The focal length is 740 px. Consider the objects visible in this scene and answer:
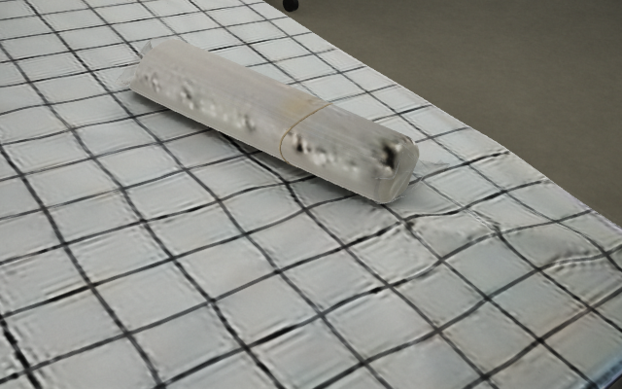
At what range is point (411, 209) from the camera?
0.477 m

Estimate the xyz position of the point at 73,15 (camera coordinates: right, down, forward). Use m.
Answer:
(-0.213, -0.160, 0.658)

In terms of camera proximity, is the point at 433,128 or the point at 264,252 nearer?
the point at 264,252

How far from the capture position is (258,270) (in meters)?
0.416

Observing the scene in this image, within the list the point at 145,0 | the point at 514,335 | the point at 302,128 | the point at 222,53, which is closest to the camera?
the point at 514,335

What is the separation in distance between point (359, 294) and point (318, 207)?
78mm

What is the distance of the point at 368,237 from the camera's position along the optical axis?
453 mm

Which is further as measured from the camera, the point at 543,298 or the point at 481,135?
the point at 481,135

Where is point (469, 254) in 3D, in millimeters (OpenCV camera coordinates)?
(98, 37, 453)

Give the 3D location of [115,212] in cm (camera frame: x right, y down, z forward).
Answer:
(-11.8, 1.1, 44.2)

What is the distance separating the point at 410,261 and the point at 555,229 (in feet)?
0.358

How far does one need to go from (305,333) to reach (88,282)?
0.119 metres

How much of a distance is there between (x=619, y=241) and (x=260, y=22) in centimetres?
38.4

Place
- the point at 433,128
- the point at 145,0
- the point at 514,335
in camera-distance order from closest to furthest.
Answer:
the point at 514,335
the point at 433,128
the point at 145,0

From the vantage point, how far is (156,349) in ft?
1.184

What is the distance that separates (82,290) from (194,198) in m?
0.101

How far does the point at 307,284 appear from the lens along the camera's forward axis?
1.354ft

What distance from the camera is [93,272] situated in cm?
39.8

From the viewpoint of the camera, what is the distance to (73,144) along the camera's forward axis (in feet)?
1.620

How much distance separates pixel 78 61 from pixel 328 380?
0.360 meters

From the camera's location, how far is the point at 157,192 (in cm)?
46.4

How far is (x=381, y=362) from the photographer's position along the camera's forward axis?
1.224 feet

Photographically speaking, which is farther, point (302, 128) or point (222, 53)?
point (222, 53)
